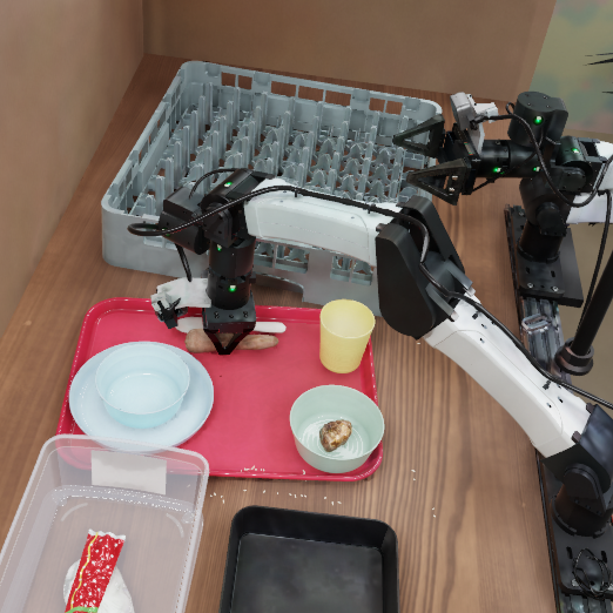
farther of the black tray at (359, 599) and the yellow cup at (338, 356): The yellow cup.
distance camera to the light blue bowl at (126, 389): 1.143 metres.
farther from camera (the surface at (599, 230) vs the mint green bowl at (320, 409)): The surface at (599, 230).
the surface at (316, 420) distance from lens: 1.145 metres.
